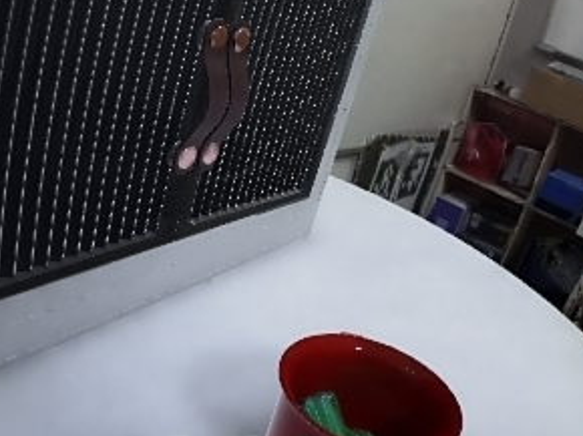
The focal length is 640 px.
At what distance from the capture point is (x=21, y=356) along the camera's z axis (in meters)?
0.33

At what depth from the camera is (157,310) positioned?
0.42 metres

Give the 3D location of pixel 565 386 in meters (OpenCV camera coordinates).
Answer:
(0.232, 0.140, 0.489)

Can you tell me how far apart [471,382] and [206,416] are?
0.712ft

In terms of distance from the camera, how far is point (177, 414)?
1.092 feet

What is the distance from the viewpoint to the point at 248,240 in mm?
513

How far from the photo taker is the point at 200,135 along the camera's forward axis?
0.38 m

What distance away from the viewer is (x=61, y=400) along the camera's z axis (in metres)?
0.31

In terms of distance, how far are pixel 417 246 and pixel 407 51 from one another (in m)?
1.18

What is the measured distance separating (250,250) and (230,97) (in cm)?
17.7

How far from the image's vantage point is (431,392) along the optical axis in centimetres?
30.5

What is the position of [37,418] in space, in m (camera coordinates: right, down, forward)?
(-0.128, 0.102, 0.294)

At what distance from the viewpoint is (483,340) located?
0.53 m

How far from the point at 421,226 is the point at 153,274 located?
431mm

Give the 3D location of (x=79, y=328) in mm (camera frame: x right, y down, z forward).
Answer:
(-128, 67, 365)

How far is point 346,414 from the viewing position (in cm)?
33.5
